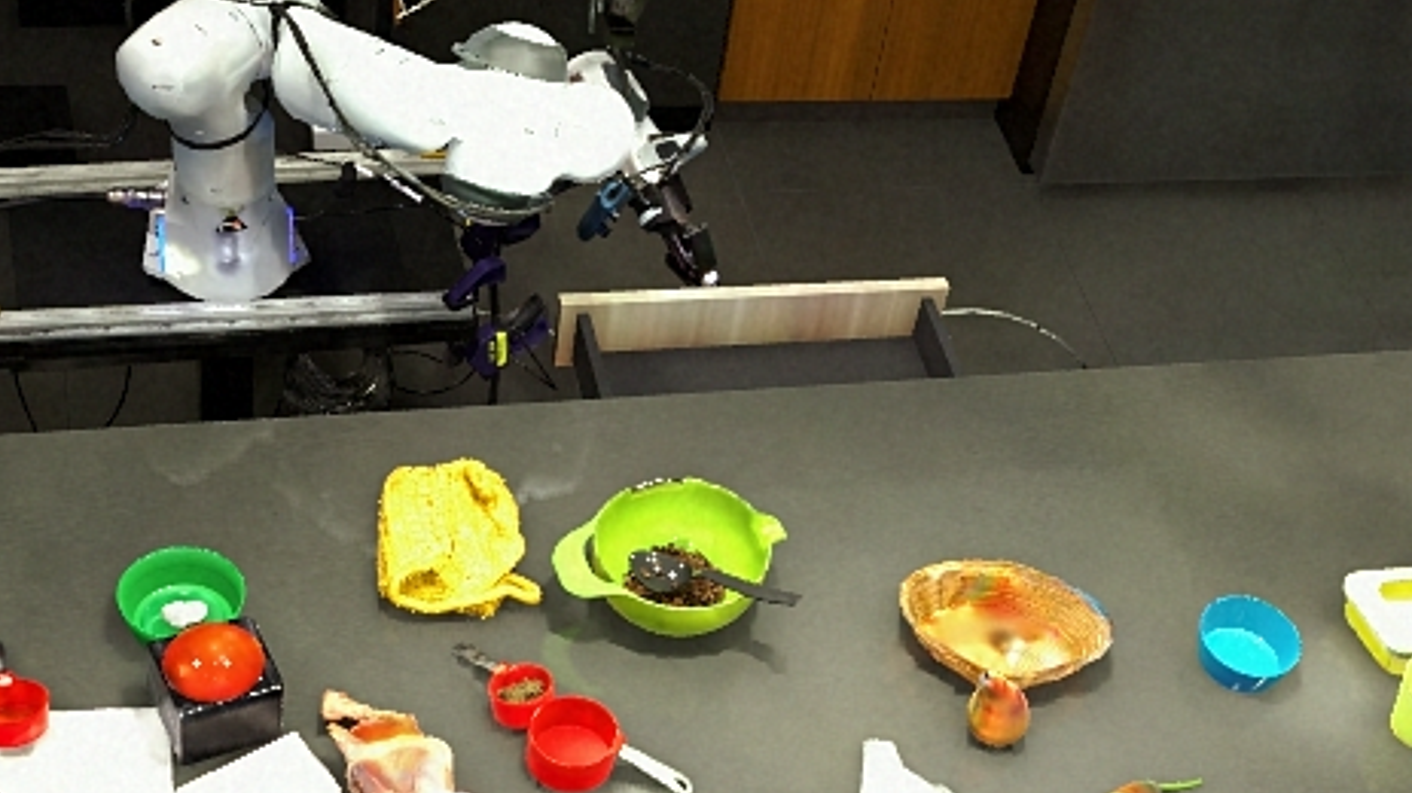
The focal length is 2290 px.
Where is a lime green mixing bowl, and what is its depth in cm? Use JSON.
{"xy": [727, 538], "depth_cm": 250.4}
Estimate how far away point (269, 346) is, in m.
2.730
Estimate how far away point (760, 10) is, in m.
4.309
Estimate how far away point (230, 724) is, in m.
2.178
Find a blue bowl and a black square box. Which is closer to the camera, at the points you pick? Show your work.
Blue bowl: pixel (1233, 651), depth ≈ 261.2 cm
Black square box: pixel (196, 690), depth ≈ 214.2 cm
Comparison: 214.2 < 261.2
Closer: black square box
